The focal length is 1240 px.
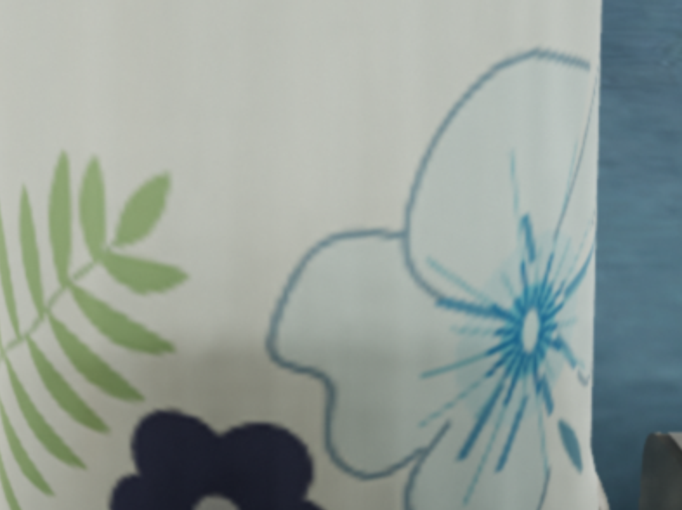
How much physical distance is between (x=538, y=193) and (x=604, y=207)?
14.8cm

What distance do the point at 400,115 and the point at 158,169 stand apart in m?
0.02

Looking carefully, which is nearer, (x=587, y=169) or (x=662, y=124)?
(x=587, y=169)

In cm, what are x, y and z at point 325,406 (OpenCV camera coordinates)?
(-0.1, 1.2, 9.6)

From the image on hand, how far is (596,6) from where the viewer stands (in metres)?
0.10

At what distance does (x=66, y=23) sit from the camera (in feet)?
0.29

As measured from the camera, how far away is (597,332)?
205 mm

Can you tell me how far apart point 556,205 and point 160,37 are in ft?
0.12

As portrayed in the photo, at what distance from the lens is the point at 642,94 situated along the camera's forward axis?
0.29 m

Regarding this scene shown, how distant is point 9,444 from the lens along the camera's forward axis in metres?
0.11

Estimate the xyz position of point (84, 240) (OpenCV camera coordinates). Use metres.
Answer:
(-0.020, -0.001, 0.094)

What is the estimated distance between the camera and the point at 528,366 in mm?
104

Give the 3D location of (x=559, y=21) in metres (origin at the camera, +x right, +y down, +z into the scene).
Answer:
(0.016, -0.017, 0.093)

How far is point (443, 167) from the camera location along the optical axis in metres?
0.09

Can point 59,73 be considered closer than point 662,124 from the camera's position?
Yes

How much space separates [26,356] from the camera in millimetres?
105

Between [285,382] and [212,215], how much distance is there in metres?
0.01

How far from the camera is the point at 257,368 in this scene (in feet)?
0.31

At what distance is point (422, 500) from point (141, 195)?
3.5 cm

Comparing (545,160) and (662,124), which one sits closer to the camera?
(545,160)

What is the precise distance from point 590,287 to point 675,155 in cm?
15.6
